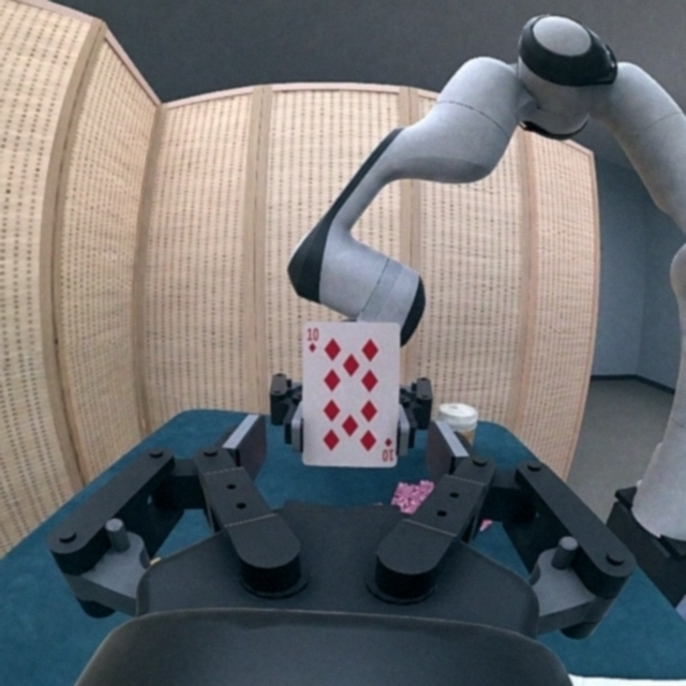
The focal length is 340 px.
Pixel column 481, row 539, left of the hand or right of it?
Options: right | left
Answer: right
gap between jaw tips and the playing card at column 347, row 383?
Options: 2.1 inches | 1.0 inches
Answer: 2.1 inches
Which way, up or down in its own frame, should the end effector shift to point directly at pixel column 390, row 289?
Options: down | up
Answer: up
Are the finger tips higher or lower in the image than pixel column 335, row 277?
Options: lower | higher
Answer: lower
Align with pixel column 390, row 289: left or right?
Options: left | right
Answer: right
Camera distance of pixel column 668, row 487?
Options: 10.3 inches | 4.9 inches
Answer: 10.3 inches
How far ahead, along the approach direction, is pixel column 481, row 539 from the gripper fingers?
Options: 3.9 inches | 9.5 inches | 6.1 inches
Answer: 6.1 inches
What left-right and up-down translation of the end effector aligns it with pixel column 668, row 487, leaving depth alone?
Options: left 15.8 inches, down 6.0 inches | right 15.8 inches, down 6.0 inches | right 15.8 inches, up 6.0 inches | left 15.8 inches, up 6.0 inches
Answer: right 15.8 inches, down 6.0 inches
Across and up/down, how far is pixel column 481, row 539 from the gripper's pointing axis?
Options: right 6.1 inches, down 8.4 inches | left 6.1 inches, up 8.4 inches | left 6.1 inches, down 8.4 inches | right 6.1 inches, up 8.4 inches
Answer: right 6.1 inches, down 8.4 inches
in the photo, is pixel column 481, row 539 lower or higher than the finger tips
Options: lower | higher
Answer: lower
